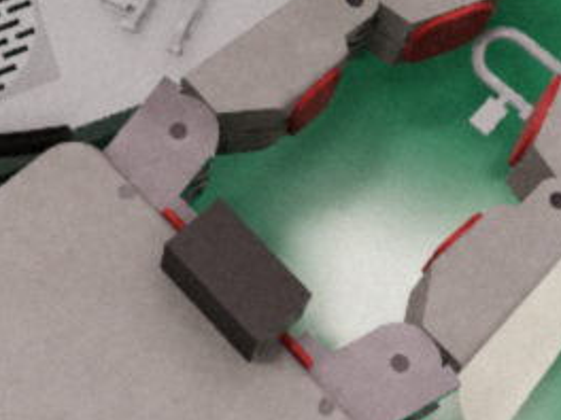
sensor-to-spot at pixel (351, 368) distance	47.1 cm
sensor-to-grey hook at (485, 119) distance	55.3 cm
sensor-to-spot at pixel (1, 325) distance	45.8 cm
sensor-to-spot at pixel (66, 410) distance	45.3 cm
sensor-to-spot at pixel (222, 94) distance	49.7 cm
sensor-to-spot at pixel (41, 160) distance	47.8 cm
